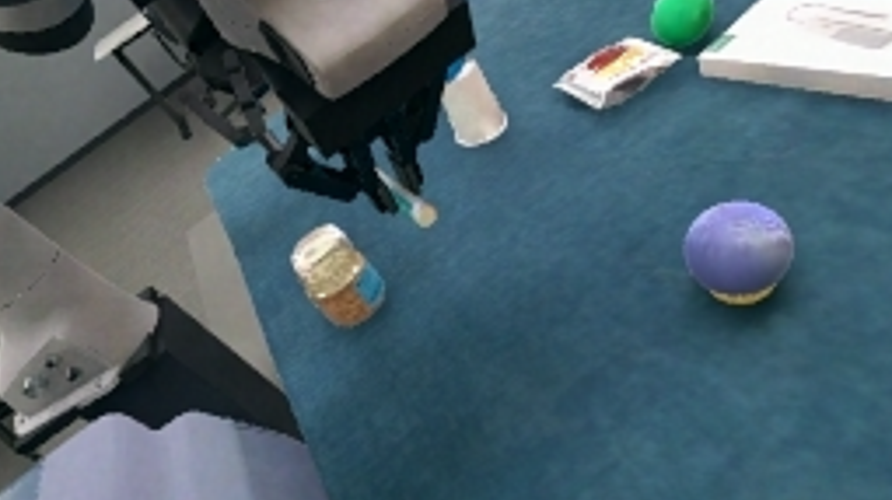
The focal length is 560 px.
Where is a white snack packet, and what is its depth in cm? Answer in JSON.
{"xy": [627, 75], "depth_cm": 58.7}
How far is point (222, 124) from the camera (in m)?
0.46
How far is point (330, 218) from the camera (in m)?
0.73
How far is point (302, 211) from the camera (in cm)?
78.5
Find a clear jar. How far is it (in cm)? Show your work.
Position in the image: (362, 295)
Edges: (309, 252), (372, 314)
Size in the image = √((372 − 309)² + (314 − 252)²) = 88 px
Physical size ≈ 9.2 cm
Depth = focal length × physical size / size in the image = 560 × 9.2 / 88 = 58.5 cm
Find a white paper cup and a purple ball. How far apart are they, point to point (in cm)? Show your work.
White paper cup: pixel (473, 103), depth ≈ 65.0 cm
Purple ball: pixel (725, 260), depth ≈ 34.6 cm
Gap in the image plane ≈ 24.4 cm
Depth gap = 65.0 − 34.6 = 30.4 cm
Straight-line distance = √(gap in the image plane² + depth gap²) = √(24.4² + 30.4²) = 39.0 cm
